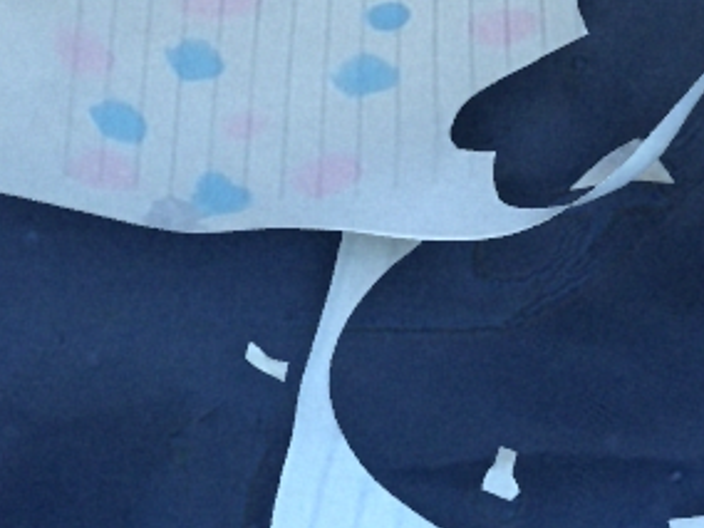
So how far is the point at [30, 92] from the point at [673, 43]?
A) 202 mm
B) 138 mm
B)

If I'm looking through this camera, how far away is the curved edge paper scrap at [333, 521]?
A) 128 mm
B) 284 mm
C) 191 mm
D) 424 mm
D)

Is it more than 1000 mm from the camera to the point at [30, 92]?
A) No
B) Yes
A)

Looking at this photo, what's the depth of the point at [197, 268]?
A) 762 mm
B) 446 mm
C) 261 mm
D) 153 mm
B)

distance from camera to the point at [519, 23]?
A) 1035 mm
B) 686 mm
C) 455 mm
C)

From this vantage point, how far off is the point at [625, 167]?
A) 118 mm
B) 62 mm
C) 226 mm
D) 432 mm
D)

